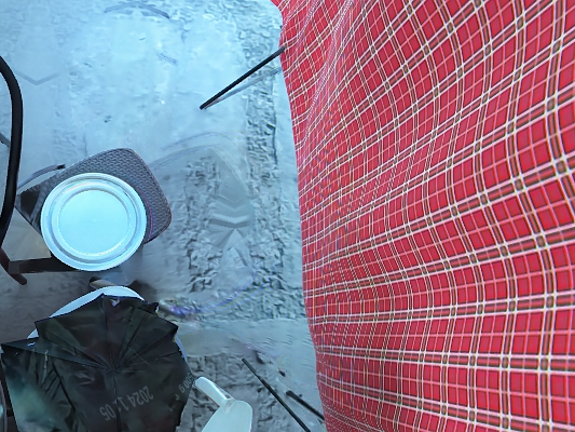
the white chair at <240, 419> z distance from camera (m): 1.3
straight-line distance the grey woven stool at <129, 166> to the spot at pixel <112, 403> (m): 0.6
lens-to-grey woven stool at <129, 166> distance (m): 1.6
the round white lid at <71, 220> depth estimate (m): 1.5
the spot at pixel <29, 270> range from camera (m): 1.5
